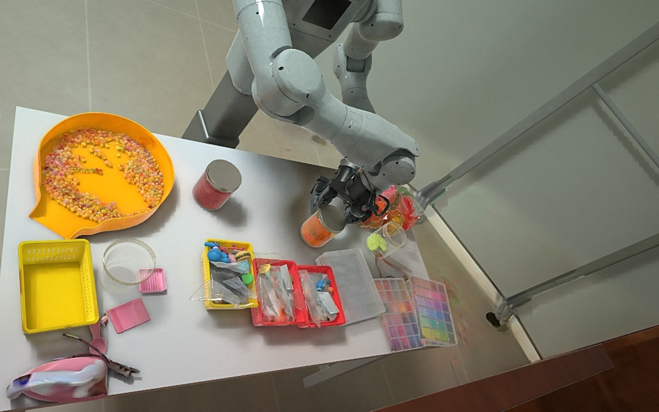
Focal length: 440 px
### Which one is more in the foreground, the clear plastic jar at (387, 239) or the orange bowl at (69, 226)?
the orange bowl

### Kindly provide the distance between the orange bowl at (69, 226) and the container at (280, 291). No need to be exact.
44 centimetres

### Work out how far the glass jar at (205, 200) is from the camera's viewpoint. No need to be exact.
102 centimetres

### Camera-to-iron at (53, 382) range? No need to be exact.
66 centimetres

### Which sits closer to the camera, the empty clear tub at (129, 253) or the container at (280, 291), in this frame?
the empty clear tub

### Which would the camera see as farther away: pixel (259, 82) or pixel (365, 34)?
pixel (365, 34)

